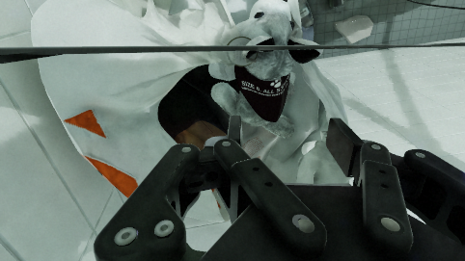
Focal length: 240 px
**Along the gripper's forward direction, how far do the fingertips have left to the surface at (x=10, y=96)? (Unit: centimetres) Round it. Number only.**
5

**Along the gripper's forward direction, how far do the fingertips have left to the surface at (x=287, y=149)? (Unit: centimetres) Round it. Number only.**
13

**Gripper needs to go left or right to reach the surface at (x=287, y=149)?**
right

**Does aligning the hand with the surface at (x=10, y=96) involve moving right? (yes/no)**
no

